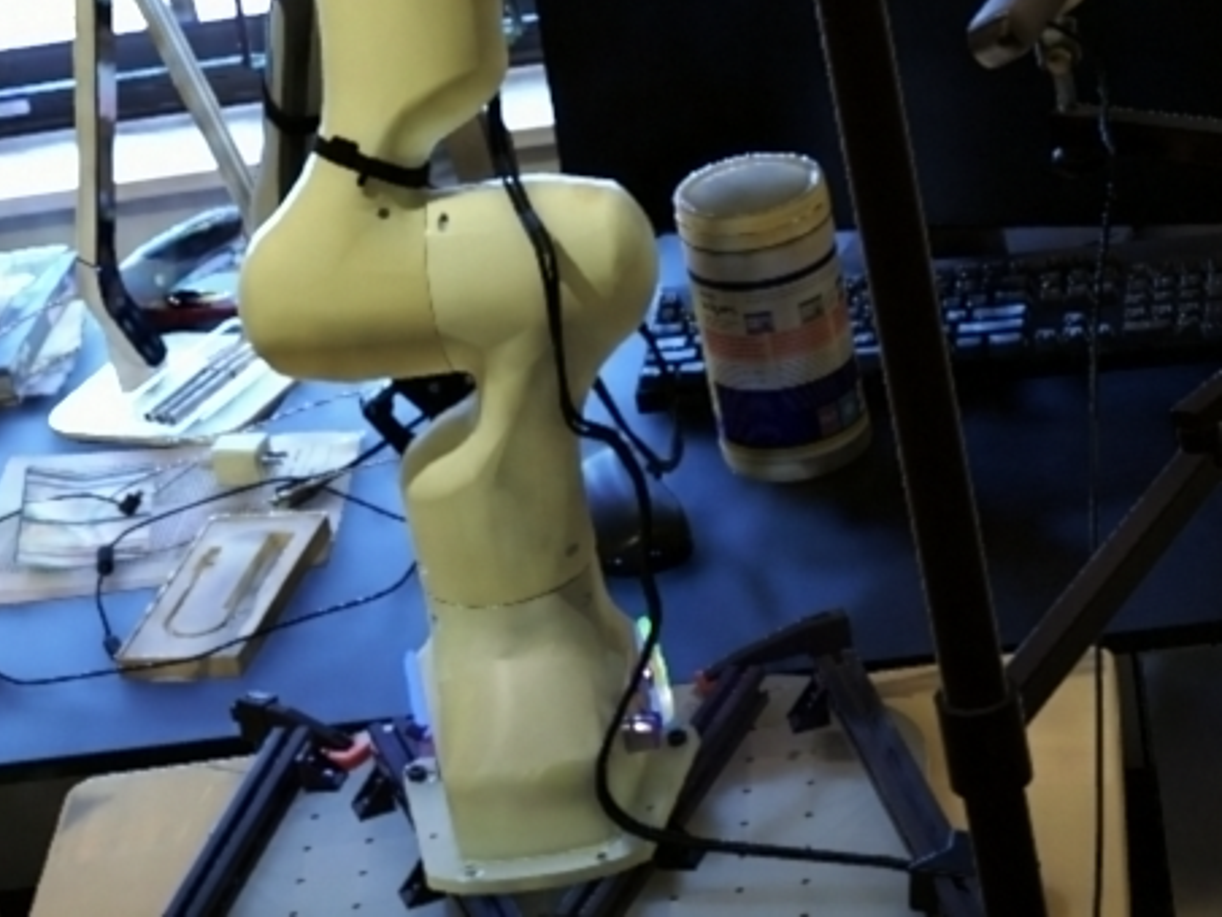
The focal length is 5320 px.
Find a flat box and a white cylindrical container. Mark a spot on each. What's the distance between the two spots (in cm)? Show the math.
Flat box: at (269, 563), depth ~ 380.0 cm
White cylindrical container: at (739, 258), depth ~ 370.4 cm
Offset in the image plane ~ 39.7 cm
Depth offset = 380.0 - 370.4 = 9.6 cm
Distance = sqrt(offset in the image plane**2 + depth offset**2) = sqrt(39.7**2 + 9.6**2) = 40.8 cm
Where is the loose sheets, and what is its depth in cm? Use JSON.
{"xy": [12, 279], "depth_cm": 425.8}
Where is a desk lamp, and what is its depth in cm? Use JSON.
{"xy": [120, 315], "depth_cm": 410.6}
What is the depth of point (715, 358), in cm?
375.5
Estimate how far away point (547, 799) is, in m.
3.185
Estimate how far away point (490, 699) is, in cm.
321.6
